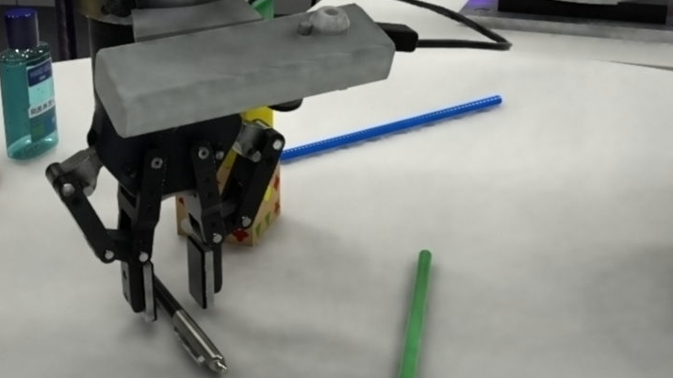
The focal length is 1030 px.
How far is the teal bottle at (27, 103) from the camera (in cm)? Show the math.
Physical span ≈ 8.7 cm
Endpoints: (23, 49), (33, 159)
Apparent span = √((33 − 23)² + (159 − 49)²) = 110 px
Depth = focal length × physical span ÷ apparent span = 1030 × 8.7 ÷ 110 = 81.5 cm
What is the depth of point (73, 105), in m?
0.924
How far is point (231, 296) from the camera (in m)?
0.608
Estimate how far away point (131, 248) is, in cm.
55.2
